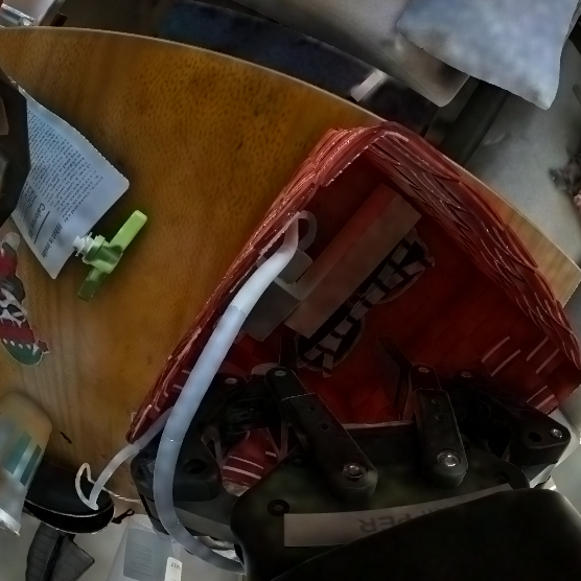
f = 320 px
Find the depth of the pillow at column 472, row 20. No need to be exact. -> 39 cm.
From the camera's viewpoint, is the translucent container at column 147, row 580 closer in than the white charging cable at column 186, row 402? Reply YES or NO. -> NO.
Depth-wise, the striped cup at column 5, row 445 or the wooden block at column 387, row 205: which comes first? -> The wooden block.
Report the depth value at point column 48, row 424. No need to be exact. -> 23 cm.
Tell me whether point column 62, row 51 is closer to the camera than point column 474, row 154. Reply YES or NO. -> YES.
Say whether point column 13, row 492 is located less than 10 cm from the camera that shot this. Reply YES or NO. -> NO.
What's the distance to point column 421, row 265 from the camera position? No need to be exact. -> 14 cm.
From where this photo was taken, how far away is point column 408, row 117? No need to be exact. -> 57 cm.
